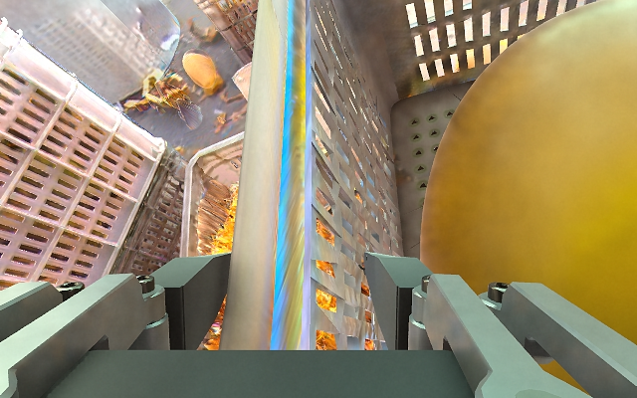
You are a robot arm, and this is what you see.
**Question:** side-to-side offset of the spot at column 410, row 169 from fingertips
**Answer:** Right: 0.116m.

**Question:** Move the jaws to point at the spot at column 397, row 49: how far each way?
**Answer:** Right: 0.094m and up: 0.169m.

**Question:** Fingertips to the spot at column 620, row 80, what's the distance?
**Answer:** 0.154m.

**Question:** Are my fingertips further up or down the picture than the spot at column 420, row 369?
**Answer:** Up.

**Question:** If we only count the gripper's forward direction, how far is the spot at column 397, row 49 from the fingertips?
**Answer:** 0.239m.

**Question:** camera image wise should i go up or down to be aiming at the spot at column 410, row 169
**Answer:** Up.

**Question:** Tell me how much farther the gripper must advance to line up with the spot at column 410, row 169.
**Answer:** 0.255m.

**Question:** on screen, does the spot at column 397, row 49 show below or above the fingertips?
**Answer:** Above.

